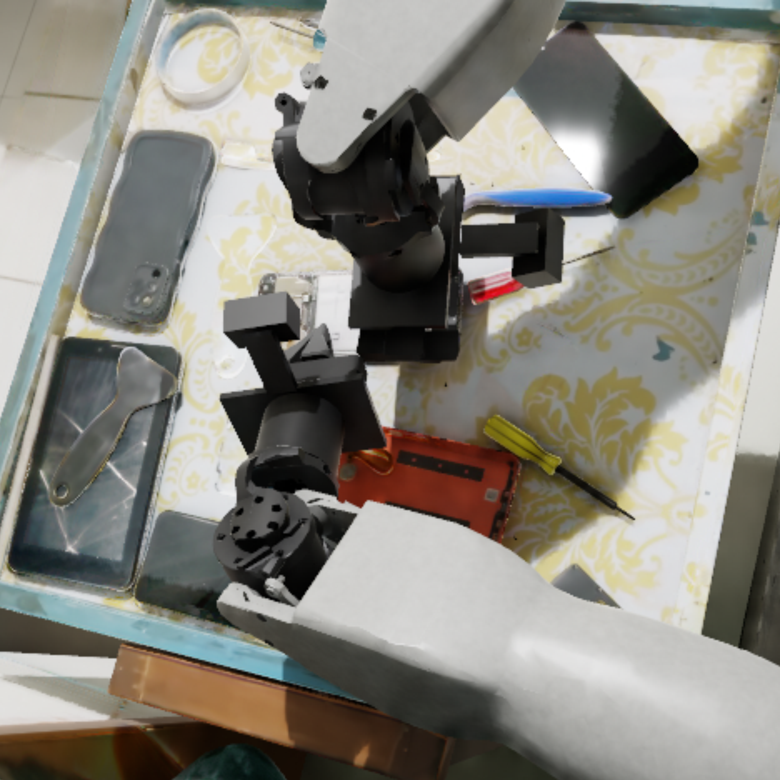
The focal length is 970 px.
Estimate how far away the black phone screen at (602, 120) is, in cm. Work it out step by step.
True span ≈ 7.4 cm
Edges: (563, 151), (640, 90)
Span in the image = √((640 - 563)² + (151 - 90)²) = 98 px
Depth = focal length · true span / span in the image = 970 · 7.4 / 98 = 73.2 cm
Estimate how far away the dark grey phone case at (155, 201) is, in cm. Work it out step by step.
True span ≈ 17.1 cm
Edges: (118, 321), (178, 131)
Span in the image = √((178 - 118)² + (321 - 131)²) = 199 px
Depth = focal length · true span / span in the image = 970 · 17.1 / 199 = 83.4 cm
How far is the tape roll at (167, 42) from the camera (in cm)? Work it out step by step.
True span ≈ 8.3 cm
Edges: (163, 83), (243, 30)
Span in the image = √((243 - 163)² + (83 - 30)²) = 96 px
Depth = focal length · true span / span in the image = 970 · 8.3 / 96 = 83.9 cm
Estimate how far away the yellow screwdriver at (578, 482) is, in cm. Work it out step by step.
True span ≈ 12.4 cm
Edges: (487, 421), (634, 519)
Span in the image = √((634 - 487)² + (519 - 421)²) = 177 px
Depth = focal length · true span / span in the image = 970 · 12.4 / 177 = 68.0 cm
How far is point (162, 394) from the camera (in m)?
0.770
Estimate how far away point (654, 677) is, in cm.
48.4
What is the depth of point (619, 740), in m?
0.480
